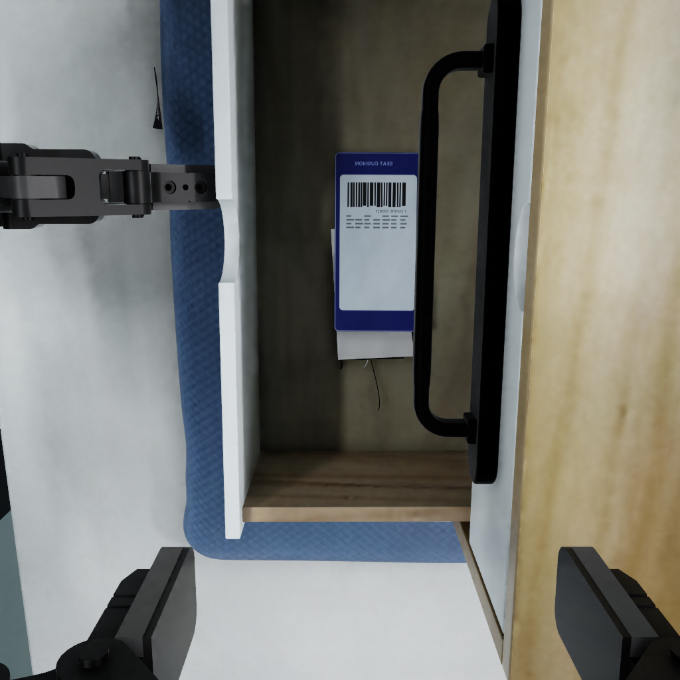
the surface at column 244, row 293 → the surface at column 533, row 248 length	176 millimeters
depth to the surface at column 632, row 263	246 millimeters
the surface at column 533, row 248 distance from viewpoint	249 millimeters
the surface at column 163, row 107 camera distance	447 millimeters
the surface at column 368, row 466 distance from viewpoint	433 millimeters
